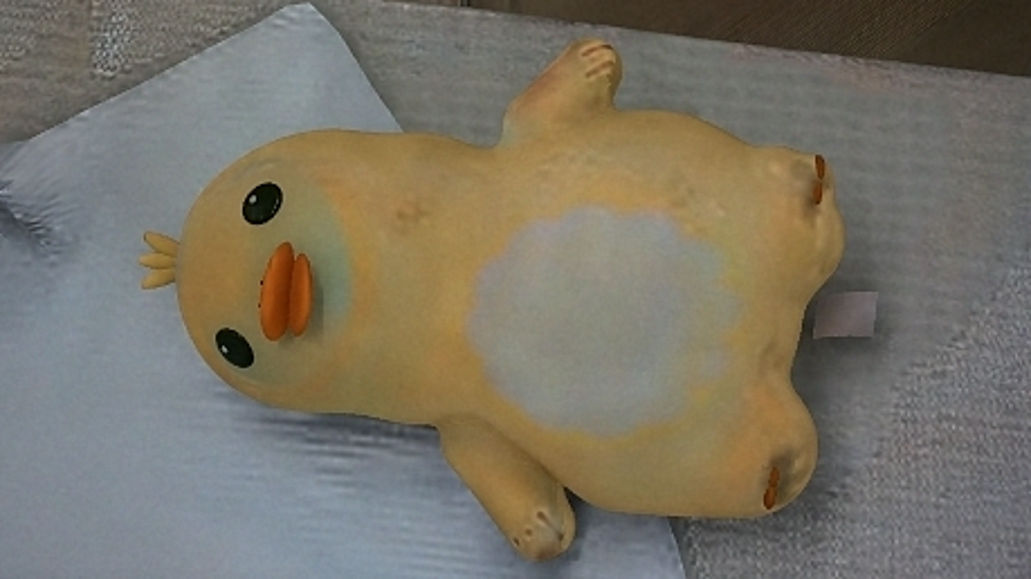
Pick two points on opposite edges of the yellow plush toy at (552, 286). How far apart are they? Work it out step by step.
Physical span ~ 18.7 cm
Edge pixels: (291, 134), (817, 441)
Apparent span = sqrt((817 - 291)**2 + (441 - 134)**2) = 609 px
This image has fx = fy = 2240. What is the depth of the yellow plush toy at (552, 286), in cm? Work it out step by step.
Distance from the camera = focal length * physical span / apparent span = 2240 * 18.7 / 609 = 68.8 cm
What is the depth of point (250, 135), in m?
0.785
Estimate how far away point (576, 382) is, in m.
0.663
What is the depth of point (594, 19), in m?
0.940
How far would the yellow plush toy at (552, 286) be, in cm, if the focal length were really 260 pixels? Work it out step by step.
Distance from the camera = focal length * physical span / apparent span = 260 * 18.7 / 609 = 8.0 cm
